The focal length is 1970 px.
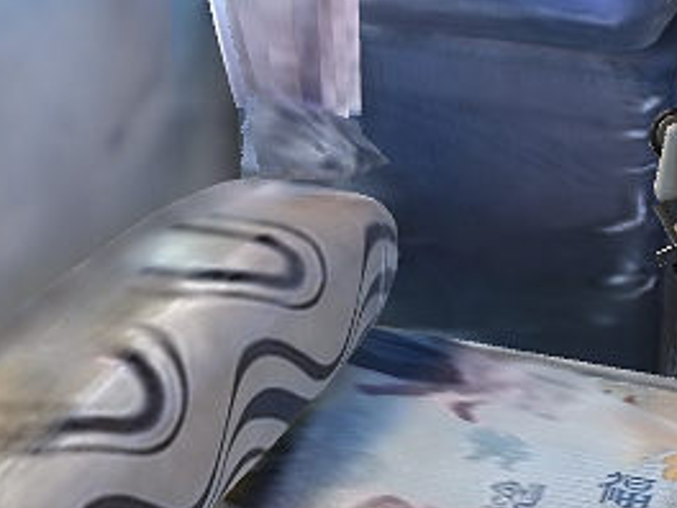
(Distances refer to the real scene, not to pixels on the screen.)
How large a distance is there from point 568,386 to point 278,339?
1.200ft

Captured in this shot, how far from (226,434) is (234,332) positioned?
104 millimetres

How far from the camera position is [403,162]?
237.9 cm

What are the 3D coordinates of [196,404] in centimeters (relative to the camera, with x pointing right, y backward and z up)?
(-13.4, -185.1, -14.1)

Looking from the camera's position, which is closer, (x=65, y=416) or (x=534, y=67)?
(x=65, y=416)

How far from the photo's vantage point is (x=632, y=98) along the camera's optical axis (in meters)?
2.217

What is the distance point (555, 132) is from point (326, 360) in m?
0.413

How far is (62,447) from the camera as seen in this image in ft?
5.664

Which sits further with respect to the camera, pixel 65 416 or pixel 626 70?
pixel 626 70

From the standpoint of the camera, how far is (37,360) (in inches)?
73.20

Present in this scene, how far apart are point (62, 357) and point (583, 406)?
58.7cm

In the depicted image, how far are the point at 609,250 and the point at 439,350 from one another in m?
0.244

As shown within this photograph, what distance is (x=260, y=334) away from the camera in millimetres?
1957

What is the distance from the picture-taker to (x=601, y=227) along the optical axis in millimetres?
2299

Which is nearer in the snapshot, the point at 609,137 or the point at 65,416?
the point at 65,416

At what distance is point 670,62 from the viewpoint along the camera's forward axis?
2223mm

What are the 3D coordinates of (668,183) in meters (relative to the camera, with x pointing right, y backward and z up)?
(0.339, -2.018, 0.073)

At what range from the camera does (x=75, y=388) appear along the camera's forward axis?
5.922ft

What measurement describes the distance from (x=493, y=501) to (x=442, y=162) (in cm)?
54.7

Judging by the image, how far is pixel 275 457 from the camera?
2029 millimetres

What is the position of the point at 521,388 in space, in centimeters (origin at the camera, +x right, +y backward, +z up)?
(20.1, -215.4, -14.7)
